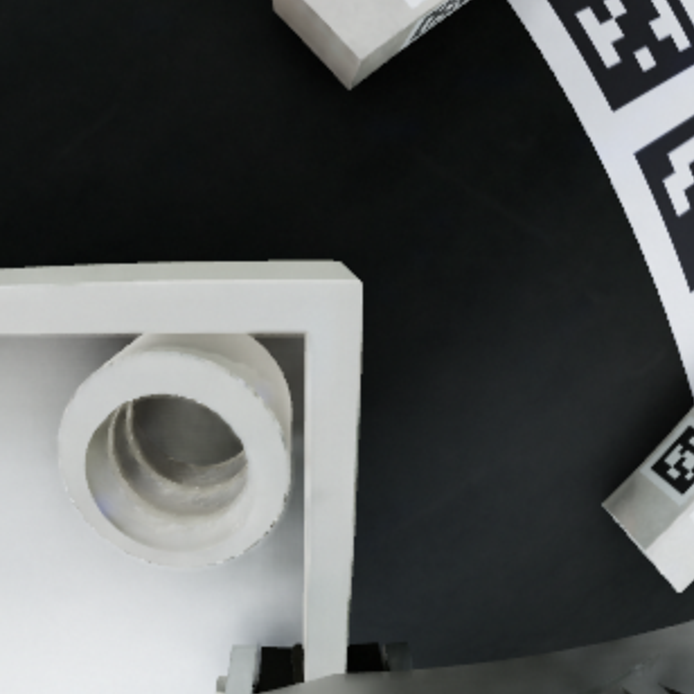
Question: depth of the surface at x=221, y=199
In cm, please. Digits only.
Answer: 13.8

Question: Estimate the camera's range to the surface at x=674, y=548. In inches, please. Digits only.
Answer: 5.6

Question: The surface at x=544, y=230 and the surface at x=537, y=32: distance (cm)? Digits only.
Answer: 5.6

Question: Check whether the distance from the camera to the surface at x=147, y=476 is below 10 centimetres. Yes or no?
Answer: yes

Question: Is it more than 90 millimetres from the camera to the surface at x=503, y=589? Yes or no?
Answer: yes

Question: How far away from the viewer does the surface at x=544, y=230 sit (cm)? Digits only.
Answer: 14.6

